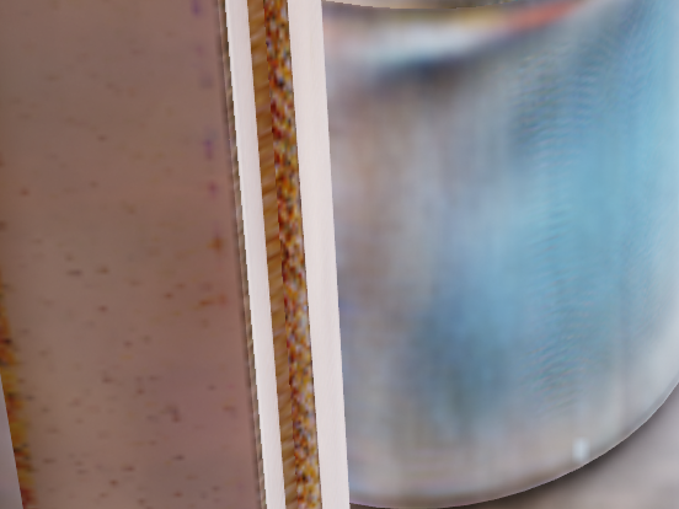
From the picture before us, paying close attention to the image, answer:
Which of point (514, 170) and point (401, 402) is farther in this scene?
point (401, 402)

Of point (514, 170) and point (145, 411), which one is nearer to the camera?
point (145, 411)

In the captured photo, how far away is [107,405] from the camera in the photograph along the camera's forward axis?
503 millimetres

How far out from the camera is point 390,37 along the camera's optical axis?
72.1 centimetres

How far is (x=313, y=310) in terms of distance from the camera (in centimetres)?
56.0

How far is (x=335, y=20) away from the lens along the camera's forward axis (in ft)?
2.360

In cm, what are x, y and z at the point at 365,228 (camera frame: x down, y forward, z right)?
(-0.7, 76.9, 0.7)

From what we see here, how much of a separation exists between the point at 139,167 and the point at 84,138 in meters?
0.011

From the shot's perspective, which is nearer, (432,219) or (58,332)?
(58,332)

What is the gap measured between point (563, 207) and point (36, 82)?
1.134 feet

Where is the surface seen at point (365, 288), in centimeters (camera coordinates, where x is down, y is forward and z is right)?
(1.0, 78.5, 0.7)

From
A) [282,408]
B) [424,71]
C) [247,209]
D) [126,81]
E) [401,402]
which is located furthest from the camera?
[401,402]

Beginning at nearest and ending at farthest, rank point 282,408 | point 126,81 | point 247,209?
point 126,81, point 247,209, point 282,408

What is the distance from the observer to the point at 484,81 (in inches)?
28.98

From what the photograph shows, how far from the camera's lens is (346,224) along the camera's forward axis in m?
0.769

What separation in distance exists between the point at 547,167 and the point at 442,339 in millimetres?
64

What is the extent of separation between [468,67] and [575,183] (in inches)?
2.48

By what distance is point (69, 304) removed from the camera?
1.595 ft

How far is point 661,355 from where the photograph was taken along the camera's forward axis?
0.861 m

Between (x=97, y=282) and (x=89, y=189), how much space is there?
0.83 inches

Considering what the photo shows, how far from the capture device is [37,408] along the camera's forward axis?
503 millimetres

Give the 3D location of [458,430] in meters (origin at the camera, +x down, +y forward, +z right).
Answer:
(0.052, 0.825, 0.035)
